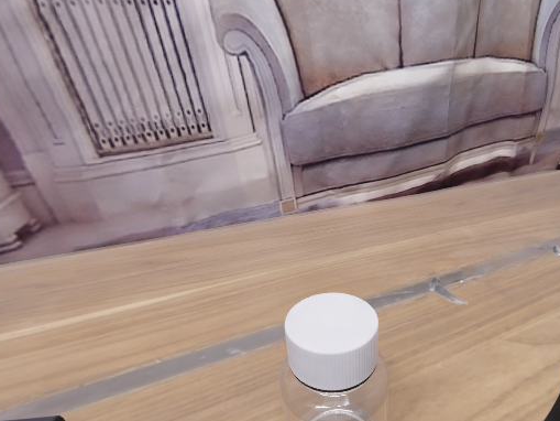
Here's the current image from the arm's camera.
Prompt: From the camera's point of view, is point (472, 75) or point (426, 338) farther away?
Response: Point (472, 75).

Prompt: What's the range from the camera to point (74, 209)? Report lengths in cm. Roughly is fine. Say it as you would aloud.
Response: Forty-three centimetres.

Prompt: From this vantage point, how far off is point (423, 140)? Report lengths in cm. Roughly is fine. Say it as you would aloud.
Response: Fifty-one centimetres.

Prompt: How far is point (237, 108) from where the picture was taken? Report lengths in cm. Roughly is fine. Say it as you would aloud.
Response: Forty-four centimetres.

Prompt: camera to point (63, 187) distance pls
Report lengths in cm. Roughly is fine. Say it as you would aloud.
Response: Forty-two centimetres.

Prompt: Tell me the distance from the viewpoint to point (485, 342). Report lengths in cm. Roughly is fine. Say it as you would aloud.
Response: Eighteen centimetres.

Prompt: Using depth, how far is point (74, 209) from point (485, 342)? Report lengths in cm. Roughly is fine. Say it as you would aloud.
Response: Forty-eight centimetres.

